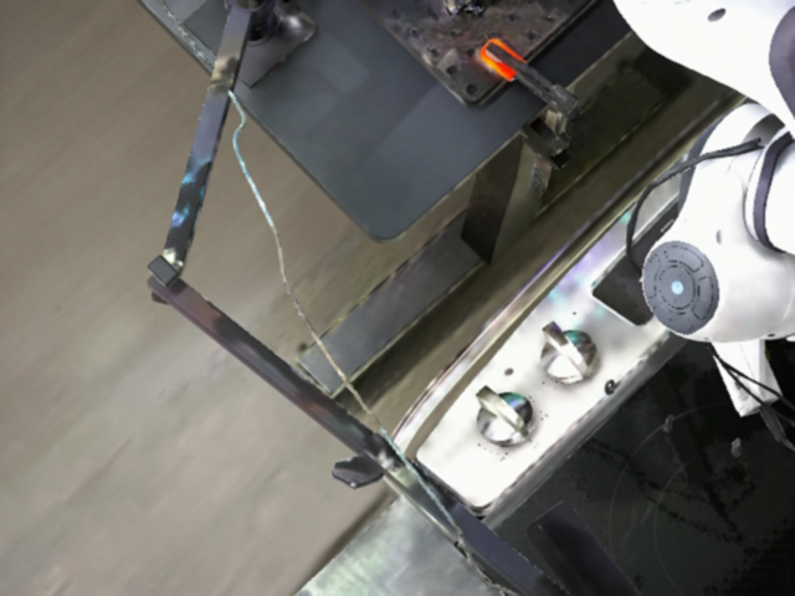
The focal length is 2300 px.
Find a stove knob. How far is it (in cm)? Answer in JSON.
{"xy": [575, 354], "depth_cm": 200.9}
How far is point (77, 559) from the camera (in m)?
2.90
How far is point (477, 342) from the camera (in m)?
2.21
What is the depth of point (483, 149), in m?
2.08
